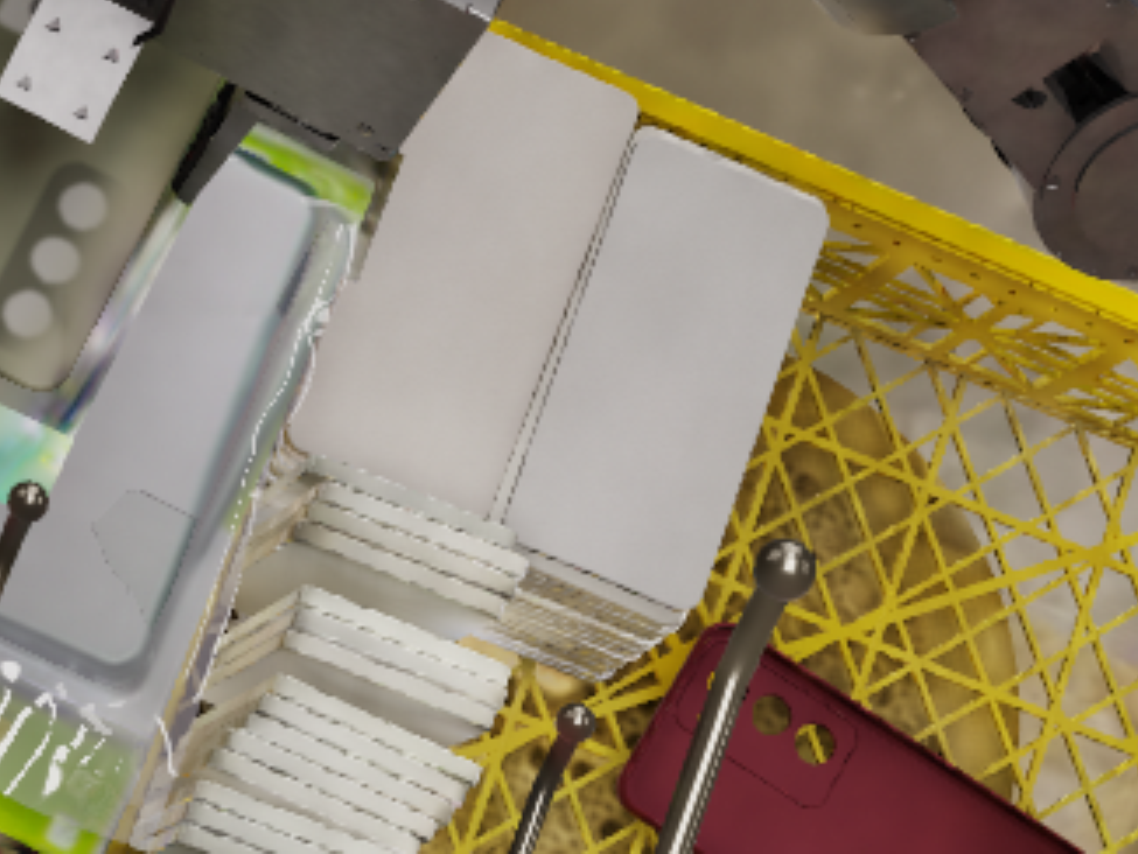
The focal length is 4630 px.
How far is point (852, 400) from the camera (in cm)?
169.1
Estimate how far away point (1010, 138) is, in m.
1.134
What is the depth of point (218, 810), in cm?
144.9
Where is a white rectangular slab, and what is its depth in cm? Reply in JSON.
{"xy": [691, 313], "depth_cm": 155.0}
